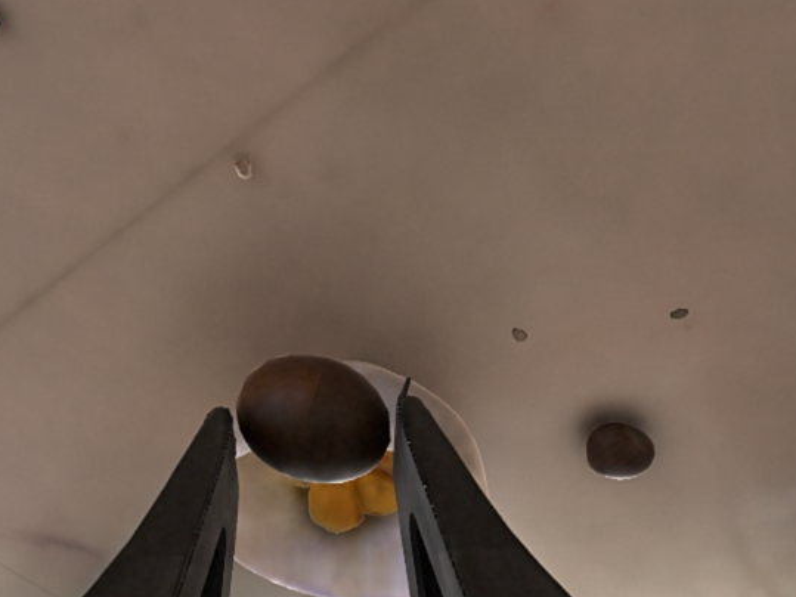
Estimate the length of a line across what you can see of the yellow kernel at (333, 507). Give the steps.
Physical span ≈ 2.5 cm
Endpoints: (308, 509), (360, 505)
Span in pixels = √((360 − 308)² + (509 − 505)²) = 52 px
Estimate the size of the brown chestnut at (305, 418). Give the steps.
Physical span ≈ 2.7 cm
Endpoints: (238, 418), (389, 418)
Span in pixels = 389 − 238 = 151 px
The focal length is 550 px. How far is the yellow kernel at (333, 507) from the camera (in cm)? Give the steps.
Distance = focal length × physical span / span in pixels = 550 × 2.5 / 52 = 26.4 cm
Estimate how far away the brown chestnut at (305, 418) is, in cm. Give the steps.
Distance = focal length × physical span / span in pixels = 550 × 2.7 / 151 = 9.8 cm
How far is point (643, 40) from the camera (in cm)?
16.0
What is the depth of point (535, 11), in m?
0.159
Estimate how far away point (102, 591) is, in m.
0.060
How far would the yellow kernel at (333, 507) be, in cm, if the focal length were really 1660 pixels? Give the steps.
Distance = focal length × physical span / span in pixels = 1660 × 2.5 / 52 = 79.8 cm
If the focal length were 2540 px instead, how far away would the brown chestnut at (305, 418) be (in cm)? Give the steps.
Distance = focal length × physical span / span in pixels = 2540 × 2.7 / 151 = 45.4 cm
